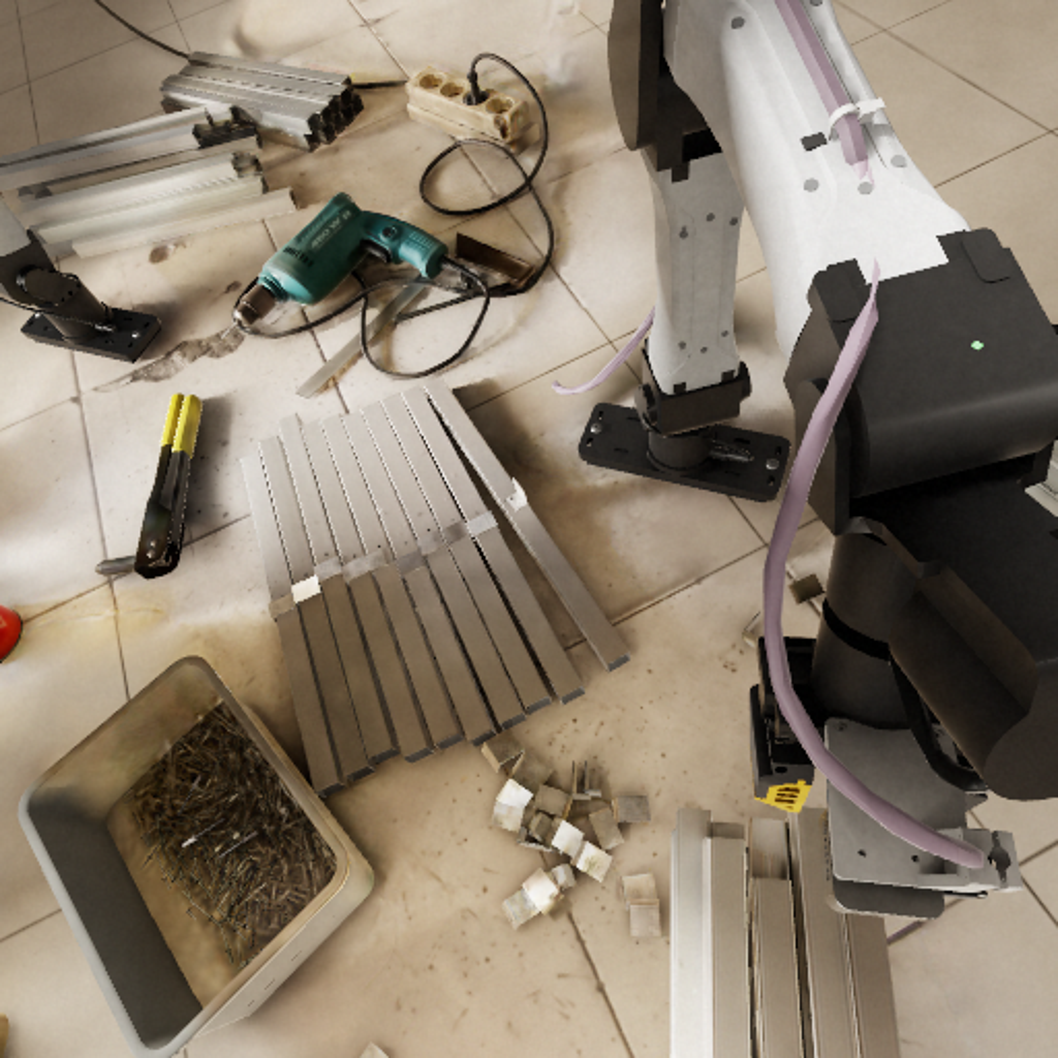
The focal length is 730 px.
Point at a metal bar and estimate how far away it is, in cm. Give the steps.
Location: (410, 633)
Opposite edges: (385, 566), (450, 745)
Span in pixels = √((450 − 385)² + (745 − 566)²) = 190 px
Physical span ≈ 18.1 cm
Distance from the camera = focal length × physical span / span in pixels = 730 × 18.1 / 190 = 69.5 cm
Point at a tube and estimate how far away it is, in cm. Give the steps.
Location: (728, 1021)
Opposite edges: (702, 947), (747, 947)
Span in pixels = 747 − 702 = 45 px
Physical span ≈ 2.6 cm
Distance from the camera = focal length × physical span / span in pixels = 730 × 2.6 / 45 = 42.2 cm
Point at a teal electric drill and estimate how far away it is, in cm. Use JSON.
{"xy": [308, 251], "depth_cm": 89.5}
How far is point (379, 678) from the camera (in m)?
0.646
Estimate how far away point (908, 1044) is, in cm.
48.2
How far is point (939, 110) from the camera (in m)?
0.933
